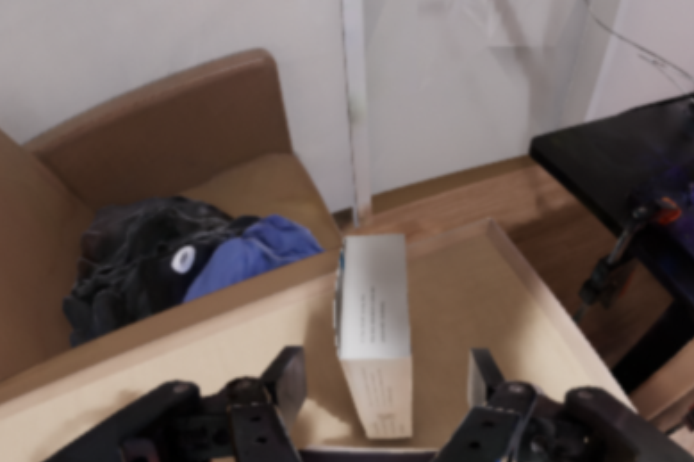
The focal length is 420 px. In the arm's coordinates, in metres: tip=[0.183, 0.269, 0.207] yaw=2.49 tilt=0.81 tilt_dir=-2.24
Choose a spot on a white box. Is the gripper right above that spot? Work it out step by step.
White box: at (364, 257)
Spot straight below the gripper: (391, 441)
Error right in the picture: about -0.012 m
Error up in the picture: about 0.052 m
Picture right, in the arm's axes = (cos(yaw), sin(yaw)) = (cos(2.49), sin(2.49)) = (-0.795, 0.606)
Picture up, in the arm's axes = (-sin(yaw), cos(yaw)) = (-0.606, -0.795)
Move = error right * picture right + error up * picture up = -0.012 * (-0.795, 0.606) + 0.052 * (-0.606, -0.795) = (-0.022, -0.049) m
Target = tip + move = (0.183, 0.269) + (-0.022, -0.049) = (0.161, 0.220) m
Distance to move = sqrt((-0.022)^2 + (-0.049)^2) = 0.054 m
Lined up (within 0.02 m)? 0.054 >= 0.02, so no
